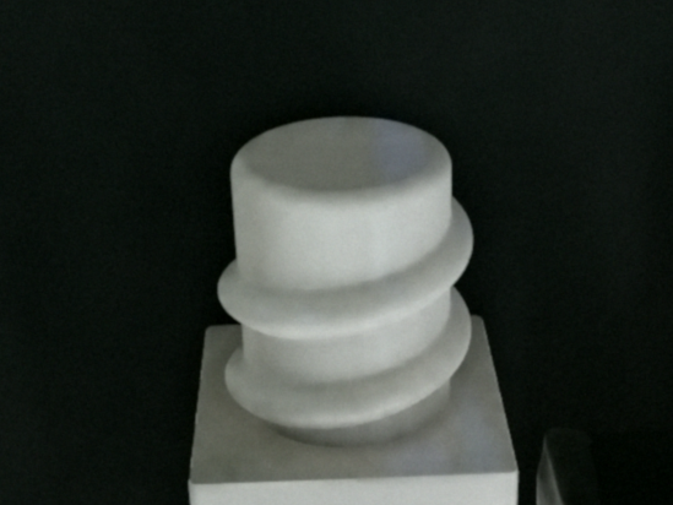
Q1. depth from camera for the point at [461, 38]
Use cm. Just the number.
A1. 14.3

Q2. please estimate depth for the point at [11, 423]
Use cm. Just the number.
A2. 16.1

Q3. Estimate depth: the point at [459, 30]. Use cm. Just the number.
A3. 14.2

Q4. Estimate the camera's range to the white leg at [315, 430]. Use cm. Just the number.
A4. 13.3

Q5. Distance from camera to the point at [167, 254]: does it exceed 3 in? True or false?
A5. true

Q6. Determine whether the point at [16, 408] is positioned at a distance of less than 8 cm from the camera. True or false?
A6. false

